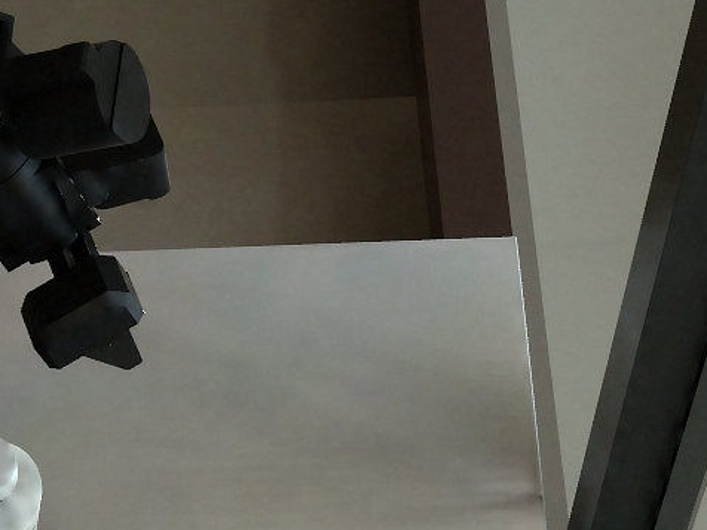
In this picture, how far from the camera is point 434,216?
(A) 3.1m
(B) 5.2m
A

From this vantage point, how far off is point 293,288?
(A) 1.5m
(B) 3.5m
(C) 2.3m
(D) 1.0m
C

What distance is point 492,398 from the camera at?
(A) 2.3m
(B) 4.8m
A

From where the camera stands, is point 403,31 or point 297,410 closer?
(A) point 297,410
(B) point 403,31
A

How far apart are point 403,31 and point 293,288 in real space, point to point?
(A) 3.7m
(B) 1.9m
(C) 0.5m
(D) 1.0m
D

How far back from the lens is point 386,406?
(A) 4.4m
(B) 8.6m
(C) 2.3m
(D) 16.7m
C

